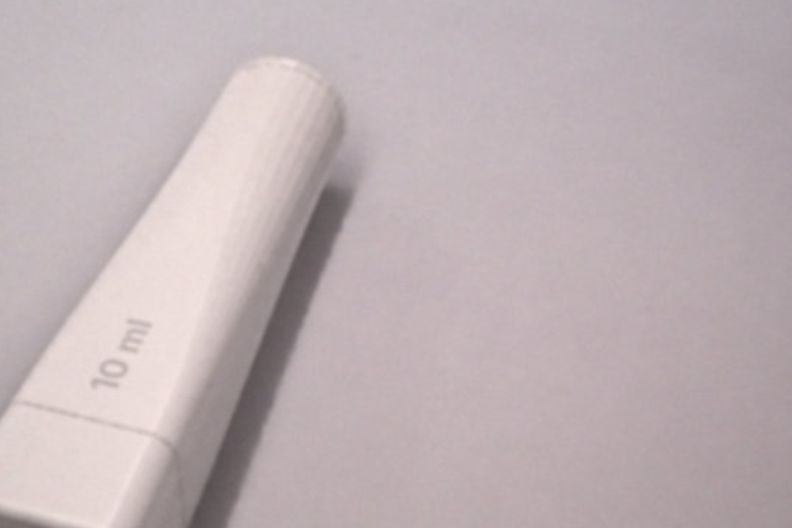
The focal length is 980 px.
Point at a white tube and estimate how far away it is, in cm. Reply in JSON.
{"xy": [93, 495], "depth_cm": 9.5}
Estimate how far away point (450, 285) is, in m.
0.148
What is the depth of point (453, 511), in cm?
11.7
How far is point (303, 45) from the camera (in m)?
0.207
